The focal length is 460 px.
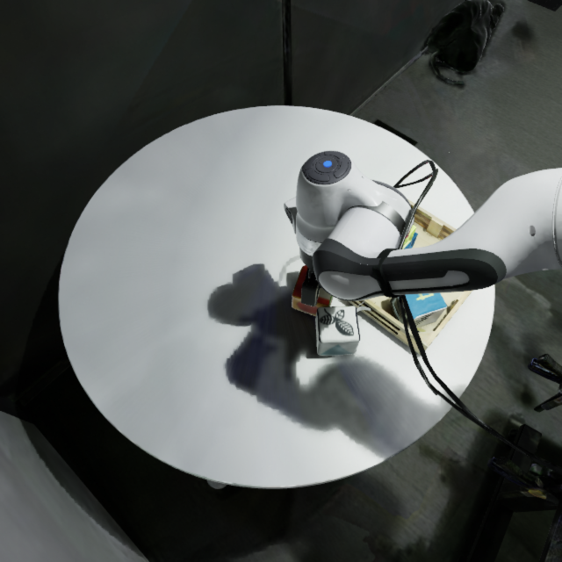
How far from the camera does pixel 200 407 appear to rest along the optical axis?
92.6cm

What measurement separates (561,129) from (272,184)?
1826 millimetres

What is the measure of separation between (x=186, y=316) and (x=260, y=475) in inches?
14.42

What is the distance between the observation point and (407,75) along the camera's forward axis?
8.139 feet

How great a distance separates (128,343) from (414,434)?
24.17 inches

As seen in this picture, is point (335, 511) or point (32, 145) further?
point (335, 511)

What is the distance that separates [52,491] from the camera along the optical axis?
1244mm

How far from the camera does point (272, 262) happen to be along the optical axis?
1.082m

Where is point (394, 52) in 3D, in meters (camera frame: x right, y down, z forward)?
(0.562, -1.130, 2.292)

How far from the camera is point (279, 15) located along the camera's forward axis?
150.2 cm

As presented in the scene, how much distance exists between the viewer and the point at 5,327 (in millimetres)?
1424

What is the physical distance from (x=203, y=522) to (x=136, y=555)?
21.5cm

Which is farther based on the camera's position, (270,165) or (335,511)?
(335,511)

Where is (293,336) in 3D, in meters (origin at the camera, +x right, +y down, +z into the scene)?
(0.027, 0.119, 0.993)

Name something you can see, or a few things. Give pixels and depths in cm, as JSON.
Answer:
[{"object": "backpack", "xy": [450, 82], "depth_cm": 243.5}]

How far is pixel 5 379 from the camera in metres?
1.572

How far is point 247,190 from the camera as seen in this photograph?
1.188 metres

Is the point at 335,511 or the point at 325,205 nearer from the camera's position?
the point at 325,205
